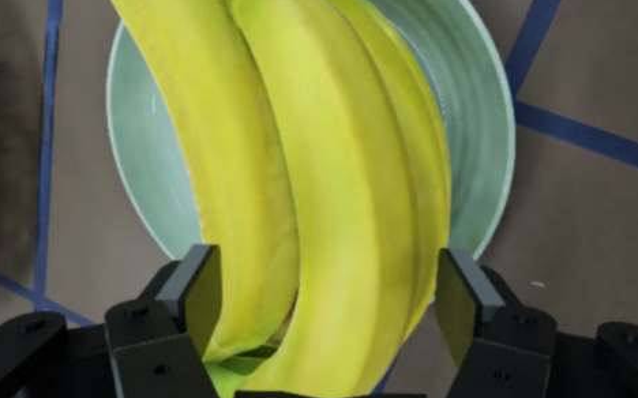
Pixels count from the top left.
### Looking from the camera, how much further away is the point at (60,203) than the point at (623,157) in centimetres? Return JSON.
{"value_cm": 11.9}

### Looking from the camera, how much further away is the point at (588,90) than the point at (460,292) in centimetres? Return JSON.
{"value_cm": 9.5}

### Looking from the camera, how much further away is the point at (21,64) than the point at (626,79) in centimetres? Return JSON.
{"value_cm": 10.0}

### What is the distance between the camera and the point at (626,184) in centimetres? Return JSON.
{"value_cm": 23.1}

### how far is it the point at (623,157) to the point at (460,292)
(Unit: centimetres) Return JSON.
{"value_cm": 14.4}

### How far is the point at (626,79) from the point at (588,90) in centimetres? Return JSON.
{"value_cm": 1.4}

